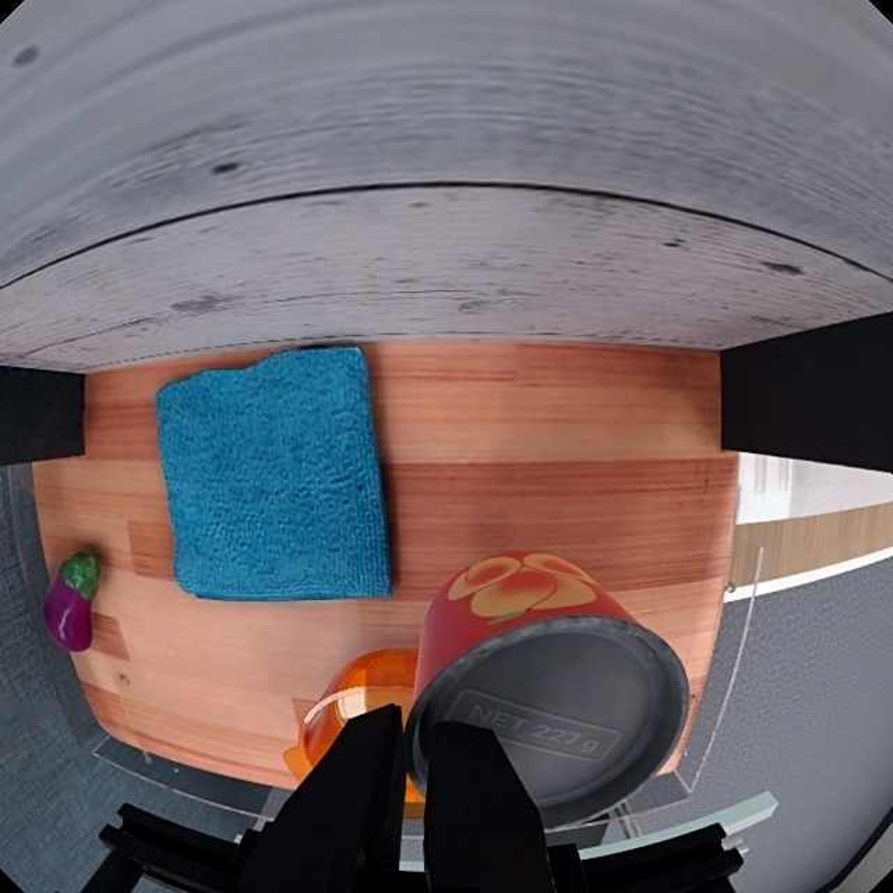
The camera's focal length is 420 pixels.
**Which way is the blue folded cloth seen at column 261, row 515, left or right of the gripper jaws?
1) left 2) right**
1)

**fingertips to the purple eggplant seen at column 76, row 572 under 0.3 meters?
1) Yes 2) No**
1)

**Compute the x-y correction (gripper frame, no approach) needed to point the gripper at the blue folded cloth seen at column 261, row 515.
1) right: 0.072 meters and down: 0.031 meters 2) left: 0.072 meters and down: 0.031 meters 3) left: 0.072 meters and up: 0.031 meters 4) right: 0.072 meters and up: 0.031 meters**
3)

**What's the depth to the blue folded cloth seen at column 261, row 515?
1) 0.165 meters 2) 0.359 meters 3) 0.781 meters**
1)

